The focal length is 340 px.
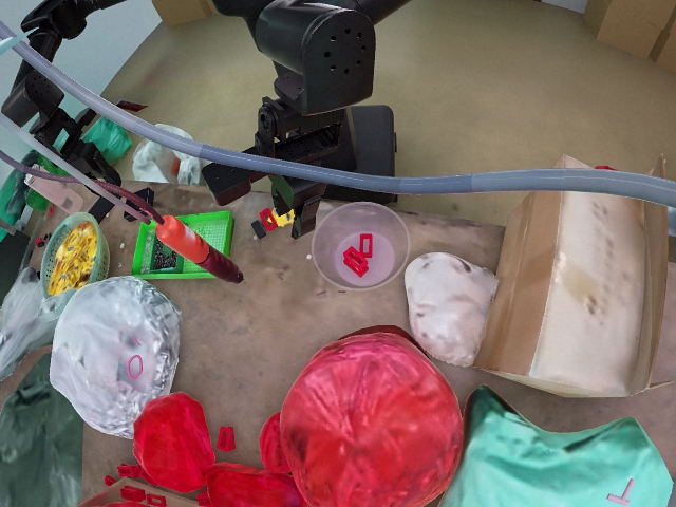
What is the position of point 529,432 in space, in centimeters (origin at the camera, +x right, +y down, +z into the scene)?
(26.1, 24.4, 36.1)

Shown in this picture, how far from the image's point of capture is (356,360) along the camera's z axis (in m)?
0.47

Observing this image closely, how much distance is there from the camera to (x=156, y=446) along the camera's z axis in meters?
0.44

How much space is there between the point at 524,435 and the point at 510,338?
140mm

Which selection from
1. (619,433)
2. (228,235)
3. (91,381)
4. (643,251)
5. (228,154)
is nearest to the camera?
(228,154)

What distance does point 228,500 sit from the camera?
0.43 metres

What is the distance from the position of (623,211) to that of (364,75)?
1.340 ft

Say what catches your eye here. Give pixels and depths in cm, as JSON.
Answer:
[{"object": "cardboard box", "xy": [592, 255], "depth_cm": 35.0}, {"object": "large red bag", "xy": [361, 448], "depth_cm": 37.9}, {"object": "clear plastic tub", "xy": [383, 231], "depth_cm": 63.3}]

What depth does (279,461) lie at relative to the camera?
1.530 ft

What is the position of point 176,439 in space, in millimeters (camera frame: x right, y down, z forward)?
(-270, 313, 460)

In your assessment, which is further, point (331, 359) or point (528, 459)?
point (331, 359)

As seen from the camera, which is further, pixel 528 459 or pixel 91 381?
pixel 91 381

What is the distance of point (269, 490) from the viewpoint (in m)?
0.45

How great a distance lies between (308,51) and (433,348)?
1.569ft

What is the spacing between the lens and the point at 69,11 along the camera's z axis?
432 millimetres

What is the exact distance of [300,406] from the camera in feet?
1.47

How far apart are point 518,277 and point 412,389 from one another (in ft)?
0.75

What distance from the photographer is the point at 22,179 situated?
0.84 metres
